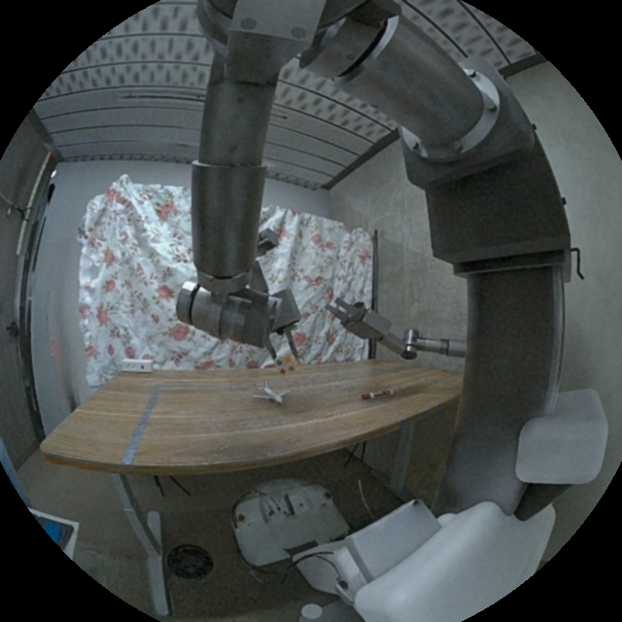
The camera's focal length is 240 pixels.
If I'm looking through this camera, how far away is the white power socket box at pixel x=139, y=365? Answer in a sentence.
The white power socket box at pixel x=139, y=365 sits about 79.6 centimetres away.
Of the toy cube at pixel x=286, y=361 and pixel x=302, y=178, which is a longer way from the camera? Answer in a sentence.
Pixel x=302, y=178 lies farther out.
Tell me the distance from the camera to pixel x=363, y=419. Tell me briefly.
56.5 centimetres or so.
